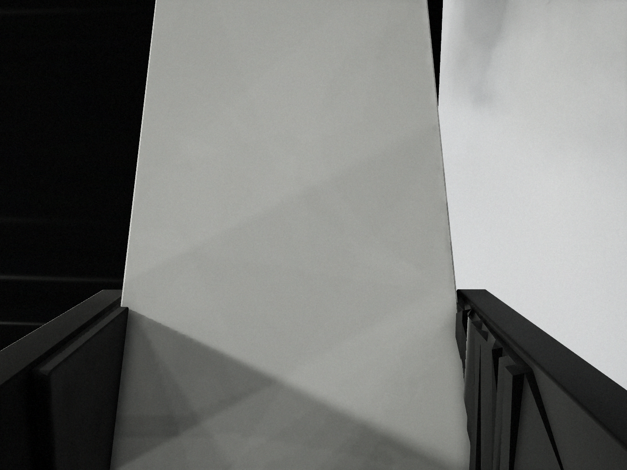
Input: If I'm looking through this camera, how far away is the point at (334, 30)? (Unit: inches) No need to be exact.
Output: 5
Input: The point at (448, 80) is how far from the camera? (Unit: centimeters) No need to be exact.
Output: 63
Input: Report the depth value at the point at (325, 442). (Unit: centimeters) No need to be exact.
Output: 11
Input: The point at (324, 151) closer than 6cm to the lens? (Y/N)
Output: N.
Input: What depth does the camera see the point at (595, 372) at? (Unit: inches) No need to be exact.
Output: 3
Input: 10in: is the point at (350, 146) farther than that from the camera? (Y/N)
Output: N.
